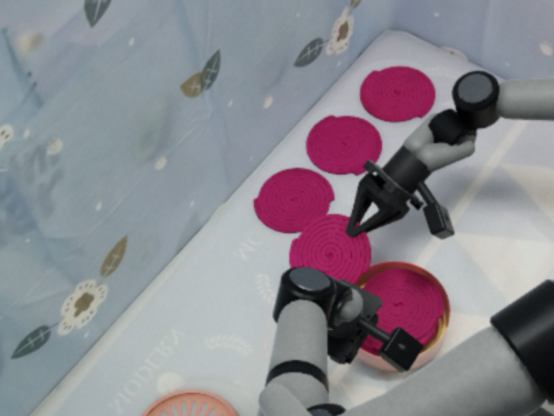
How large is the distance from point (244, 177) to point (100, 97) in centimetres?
45.6

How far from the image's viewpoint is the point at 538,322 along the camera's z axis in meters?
0.784

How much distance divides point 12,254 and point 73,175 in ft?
0.401

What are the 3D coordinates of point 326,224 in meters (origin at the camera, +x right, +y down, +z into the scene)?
(0.072, 0.024, 1.429)

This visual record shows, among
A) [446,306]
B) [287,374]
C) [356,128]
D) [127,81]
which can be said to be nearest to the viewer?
[287,374]

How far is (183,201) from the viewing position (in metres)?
1.491

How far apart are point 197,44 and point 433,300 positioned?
49.6cm

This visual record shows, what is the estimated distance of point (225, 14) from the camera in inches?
52.60

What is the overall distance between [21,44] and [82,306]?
47.1 centimetres

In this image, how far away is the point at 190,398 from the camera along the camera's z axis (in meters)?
1.421

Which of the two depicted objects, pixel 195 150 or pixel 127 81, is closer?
pixel 127 81

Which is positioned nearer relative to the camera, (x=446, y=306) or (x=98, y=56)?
(x=98, y=56)

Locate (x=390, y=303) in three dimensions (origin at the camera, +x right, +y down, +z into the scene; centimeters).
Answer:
(16.5, 13.9, 143.2)

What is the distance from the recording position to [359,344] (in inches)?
50.03

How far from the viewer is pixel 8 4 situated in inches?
39.67

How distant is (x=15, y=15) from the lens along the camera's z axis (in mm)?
1022

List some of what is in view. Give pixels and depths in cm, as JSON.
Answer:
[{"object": "magenta spiral disc", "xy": [330, 141], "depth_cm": 164.7}, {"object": "magenta mosquito coil", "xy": [408, 83], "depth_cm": 169.6}]

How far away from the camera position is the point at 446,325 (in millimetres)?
1416
